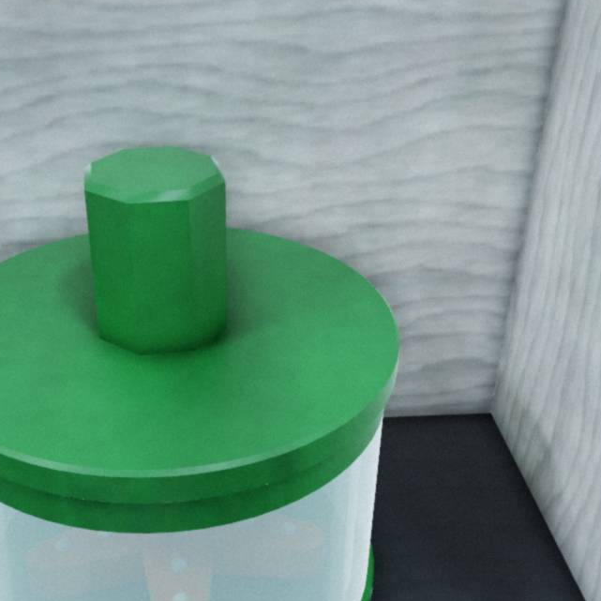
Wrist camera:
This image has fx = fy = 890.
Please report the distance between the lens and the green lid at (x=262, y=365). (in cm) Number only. 11.8
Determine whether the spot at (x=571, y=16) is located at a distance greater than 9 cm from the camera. yep
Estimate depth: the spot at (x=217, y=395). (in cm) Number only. 11.2
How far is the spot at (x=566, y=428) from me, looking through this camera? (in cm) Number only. 15.5
